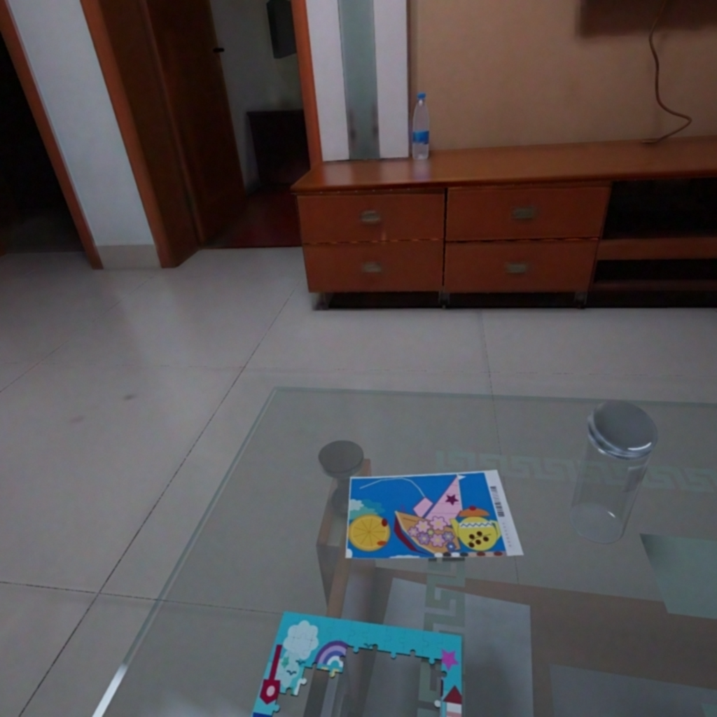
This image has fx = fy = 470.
<question>camera to the clear jar @ (603,475) distance pls</question>
<answer>about 0.41 meters</answer>
<question>What's the as-the-crow-flies distance from the clear jar @ (603,475) to the blue picture card @ (409,515)?</question>
<answer>about 0.19 meters</answer>
<question>Distance of the blue picture card @ (409,515) from the lens?</question>
<answer>about 0.49 meters</answer>
<question>Which lies at the greater depth: point (339,260) or point (93,630)?</question>
<answer>point (339,260)</answer>
<question>what depth is point (435,326) at</question>
<answer>about 1.72 meters</answer>
<question>Point (305,315) and point (93,630): distance?</question>
<answer>about 1.25 meters</answer>
